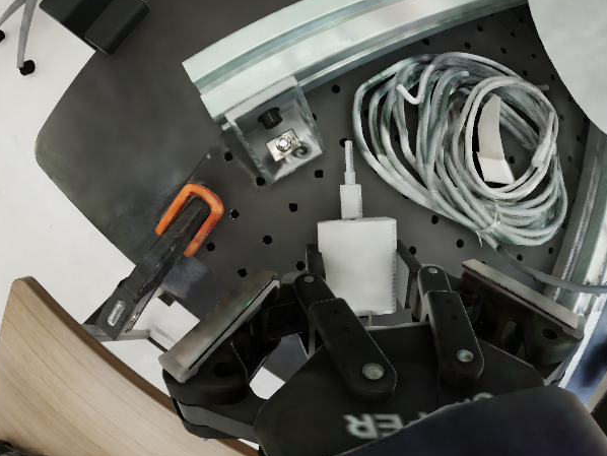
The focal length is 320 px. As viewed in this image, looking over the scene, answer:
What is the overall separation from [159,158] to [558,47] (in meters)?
0.269

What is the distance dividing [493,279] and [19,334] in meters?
0.364

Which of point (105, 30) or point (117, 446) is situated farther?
point (117, 446)

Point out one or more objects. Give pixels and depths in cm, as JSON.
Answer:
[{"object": "white charger", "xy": [367, 291], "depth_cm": 15.2}]

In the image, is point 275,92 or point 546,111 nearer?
point 275,92

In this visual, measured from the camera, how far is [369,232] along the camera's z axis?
150 mm

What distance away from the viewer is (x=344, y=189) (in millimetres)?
159

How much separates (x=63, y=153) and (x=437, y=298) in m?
0.262

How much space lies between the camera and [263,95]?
5.76 inches

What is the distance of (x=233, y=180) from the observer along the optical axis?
0.188 metres

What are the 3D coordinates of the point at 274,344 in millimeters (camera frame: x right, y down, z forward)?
(-11, 46, 119)

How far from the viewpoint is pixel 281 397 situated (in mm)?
70

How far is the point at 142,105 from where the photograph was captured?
0.194 m

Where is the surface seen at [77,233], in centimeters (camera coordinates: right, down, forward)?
(-76.5, 1.5, 89.2)

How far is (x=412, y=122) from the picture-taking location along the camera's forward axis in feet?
0.623

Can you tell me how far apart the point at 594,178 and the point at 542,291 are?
103 mm

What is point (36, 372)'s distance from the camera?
0.678 feet

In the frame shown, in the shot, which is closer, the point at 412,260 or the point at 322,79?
the point at 412,260
